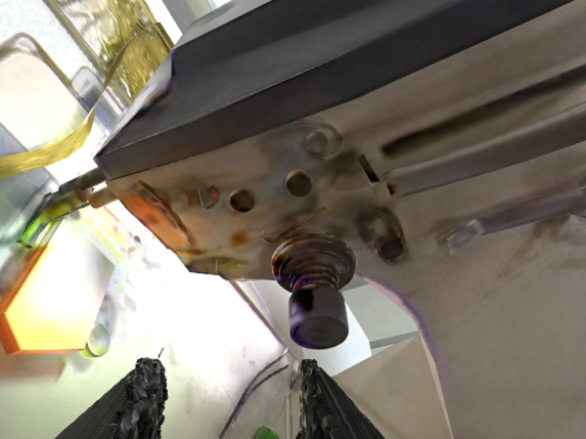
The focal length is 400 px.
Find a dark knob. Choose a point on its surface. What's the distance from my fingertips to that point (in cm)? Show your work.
Where the fingertips would meet: at (231, 383), depth ≈ 9.4 cm
Dark knob: at (316, 326), depth ≈ 11.0 cm
Forward = object depth - fingertip depth = 11.0 - 9.4 = 1.6 cm
Right of the fingertips ≈ 2.2 cm
Down from the fingertips ≈ -0.8 cm
Distance = √(forward² + right² + down²) = √(1.6² + 2.2² + (-0.8)²) = 2.8 cm
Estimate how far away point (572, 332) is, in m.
0.144
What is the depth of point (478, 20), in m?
0.092
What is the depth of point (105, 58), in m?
0.278
